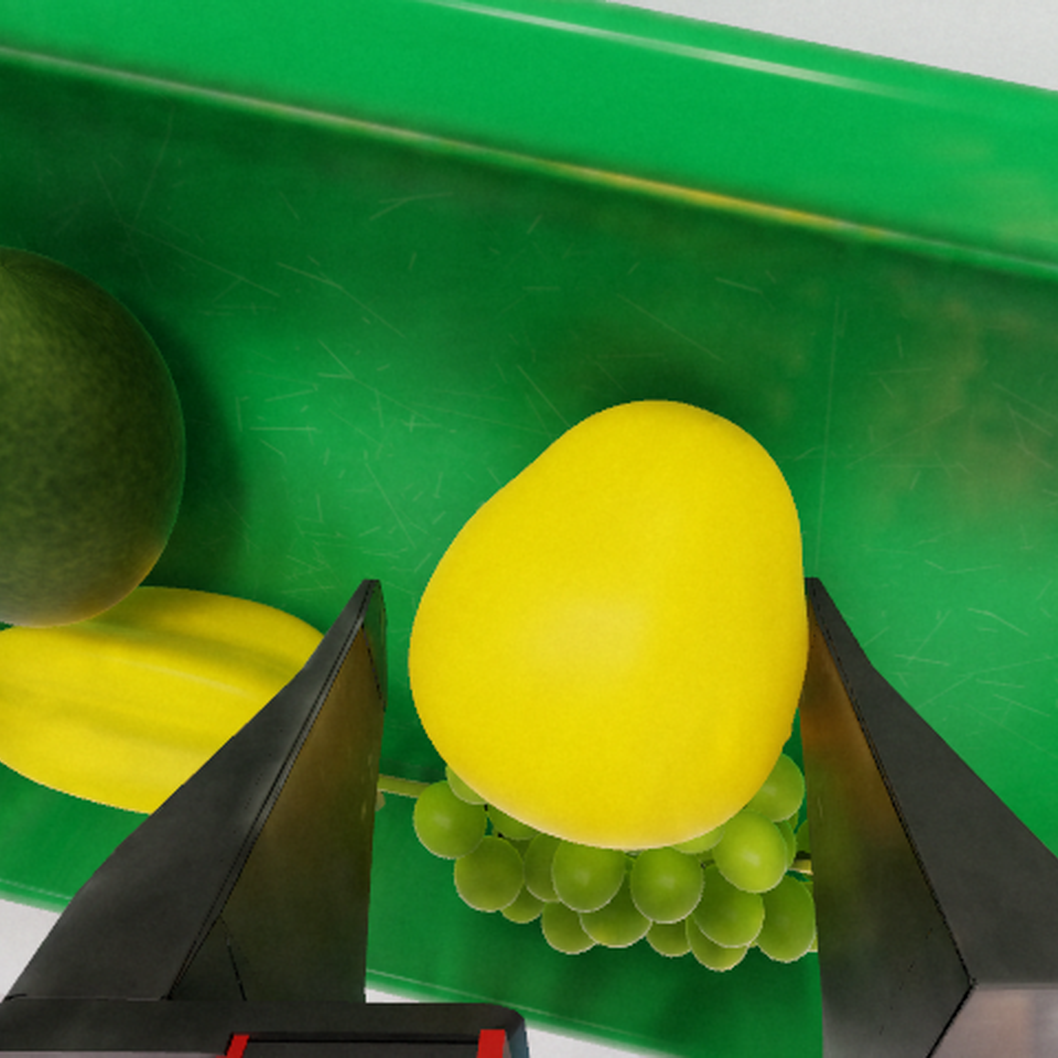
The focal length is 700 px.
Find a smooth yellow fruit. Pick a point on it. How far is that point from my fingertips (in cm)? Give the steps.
Where the fingertips would meet: pixel (595, 627), depth ≈ 15.4 cm
Smooth yellow fruit: pixel (655, 545), depth ≈ 11.2 cm
Forward = object depth - fingertip depth = 11.2 - 15.4 = -4.2 cm
Right of the fingertips ≈ 1.1 cm
Down from the fingertips ≈ -1.9 cm
Straight-line distance = √(forward² + right² + down²) = √((-4.2)² + 1.1² + (-1.9)²) = 4.7 cm
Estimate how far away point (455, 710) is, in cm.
11.6
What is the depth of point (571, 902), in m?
0.166
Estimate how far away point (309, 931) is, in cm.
11.4
